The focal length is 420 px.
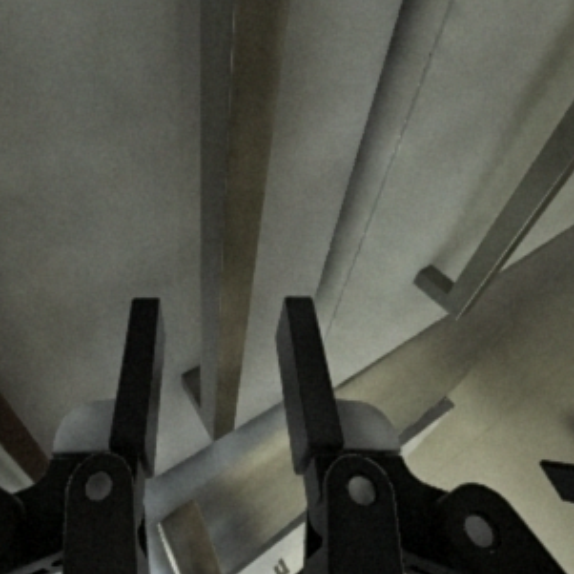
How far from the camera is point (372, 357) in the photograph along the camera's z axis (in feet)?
1.214

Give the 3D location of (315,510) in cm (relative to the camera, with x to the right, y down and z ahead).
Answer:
(0.3, 4.2, 9.4)

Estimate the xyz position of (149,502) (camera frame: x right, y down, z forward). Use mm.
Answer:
(-99, 142, 297)

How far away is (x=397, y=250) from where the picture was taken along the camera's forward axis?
0.238m

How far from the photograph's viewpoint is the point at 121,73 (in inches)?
3.40

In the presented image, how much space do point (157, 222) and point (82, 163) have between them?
35mm

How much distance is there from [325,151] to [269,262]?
5.6 centimetres

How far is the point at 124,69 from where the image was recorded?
0.086 meters

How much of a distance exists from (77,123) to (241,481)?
1.156 feet

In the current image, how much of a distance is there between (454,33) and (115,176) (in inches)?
4.55

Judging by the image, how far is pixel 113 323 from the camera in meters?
0.151

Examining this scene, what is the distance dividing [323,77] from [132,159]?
6.7 cm

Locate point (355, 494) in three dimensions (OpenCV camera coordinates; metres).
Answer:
(0.010, 0.035, 0.085)

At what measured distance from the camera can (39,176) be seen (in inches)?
3.58

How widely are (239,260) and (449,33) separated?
0.322 ft

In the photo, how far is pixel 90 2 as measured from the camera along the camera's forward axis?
72 mm

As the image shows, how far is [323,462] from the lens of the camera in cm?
9.2

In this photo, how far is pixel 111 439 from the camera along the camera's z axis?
0.271ft
